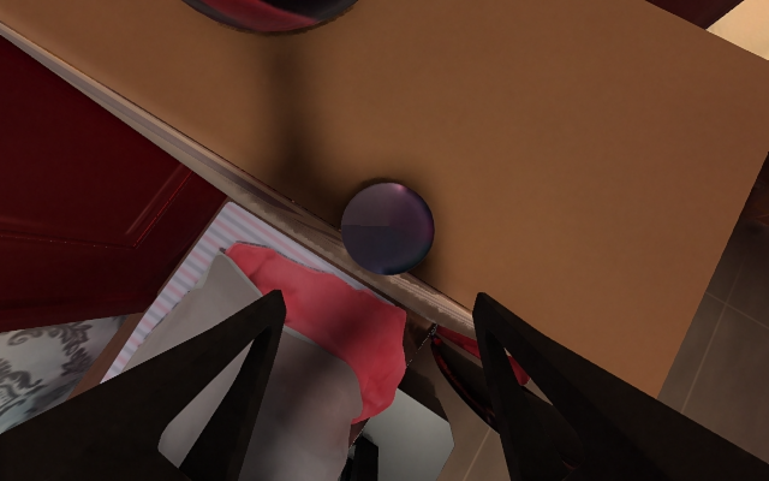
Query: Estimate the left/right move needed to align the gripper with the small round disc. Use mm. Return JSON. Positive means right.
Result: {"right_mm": 7}
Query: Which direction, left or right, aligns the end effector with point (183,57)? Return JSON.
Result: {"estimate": "left"}
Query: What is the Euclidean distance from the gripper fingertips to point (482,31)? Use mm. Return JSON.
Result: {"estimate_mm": 201}
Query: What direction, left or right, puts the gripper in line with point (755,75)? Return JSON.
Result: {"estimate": "right"}
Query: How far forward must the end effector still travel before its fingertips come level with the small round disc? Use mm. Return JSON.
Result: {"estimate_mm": 49}
